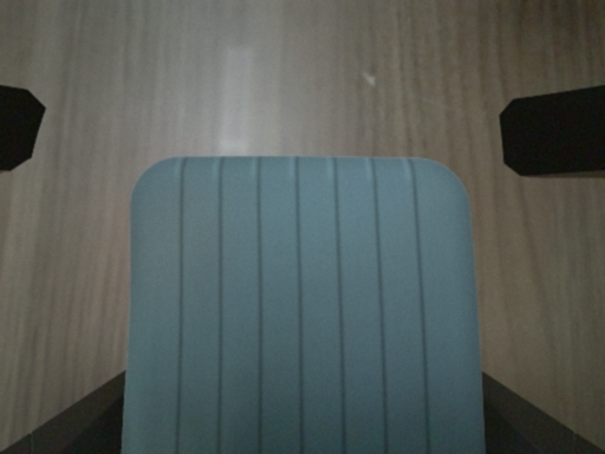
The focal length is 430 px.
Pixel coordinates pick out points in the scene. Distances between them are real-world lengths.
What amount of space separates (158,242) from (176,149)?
0.079 meters

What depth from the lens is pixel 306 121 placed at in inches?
6.47

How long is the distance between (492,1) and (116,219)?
0.170 metres

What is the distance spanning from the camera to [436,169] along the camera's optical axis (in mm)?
94

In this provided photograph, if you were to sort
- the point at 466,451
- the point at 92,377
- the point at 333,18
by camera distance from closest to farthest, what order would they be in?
the point at 466,451, the point at 92,377, the point at 333,18

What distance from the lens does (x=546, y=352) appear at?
0.153 m

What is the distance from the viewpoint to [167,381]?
88 millimetres

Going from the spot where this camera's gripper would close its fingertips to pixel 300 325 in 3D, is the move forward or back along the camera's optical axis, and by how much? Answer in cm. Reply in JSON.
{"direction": "back", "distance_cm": 3.1}

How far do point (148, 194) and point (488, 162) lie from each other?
12.7cm

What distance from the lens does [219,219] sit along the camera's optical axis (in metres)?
0.092

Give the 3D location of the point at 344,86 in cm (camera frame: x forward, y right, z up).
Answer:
(16.7, 1.6, 5.4)

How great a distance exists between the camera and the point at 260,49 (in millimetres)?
168

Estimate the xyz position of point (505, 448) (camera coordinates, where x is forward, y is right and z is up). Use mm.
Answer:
(90, 42, -46)

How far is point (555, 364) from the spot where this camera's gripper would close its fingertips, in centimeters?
9.8

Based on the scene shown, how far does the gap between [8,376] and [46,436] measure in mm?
84

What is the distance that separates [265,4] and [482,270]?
0.133 meters

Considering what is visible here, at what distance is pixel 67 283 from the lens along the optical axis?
0.502ft

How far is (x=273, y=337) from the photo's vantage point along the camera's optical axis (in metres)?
0.088

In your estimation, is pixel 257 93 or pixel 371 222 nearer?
pixel 371 222

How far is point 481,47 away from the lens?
0.171m

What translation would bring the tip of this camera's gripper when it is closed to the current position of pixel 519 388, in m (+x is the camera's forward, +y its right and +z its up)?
(0.032, 0.078, -0.015)

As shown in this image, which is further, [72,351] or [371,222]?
[72,351]

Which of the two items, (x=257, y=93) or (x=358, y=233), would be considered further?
(x=257, y=93)

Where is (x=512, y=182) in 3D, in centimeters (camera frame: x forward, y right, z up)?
(16.3, 7.9, 1.7)

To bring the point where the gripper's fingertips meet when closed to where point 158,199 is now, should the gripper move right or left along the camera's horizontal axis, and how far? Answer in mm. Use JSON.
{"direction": "left", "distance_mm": 29}

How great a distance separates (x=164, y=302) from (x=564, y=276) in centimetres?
14.2

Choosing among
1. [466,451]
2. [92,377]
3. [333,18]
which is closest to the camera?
[466,451]
